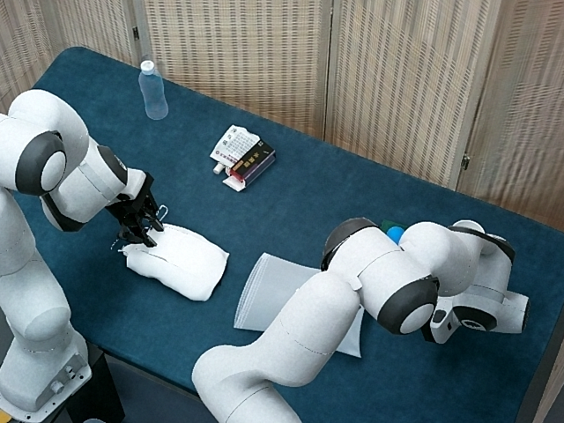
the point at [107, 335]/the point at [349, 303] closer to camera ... the point at [349, 303]
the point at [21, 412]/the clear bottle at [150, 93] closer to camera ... the point at [21, 412]
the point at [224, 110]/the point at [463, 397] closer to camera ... the point at [463, 397]
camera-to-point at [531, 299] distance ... 2.23 meters
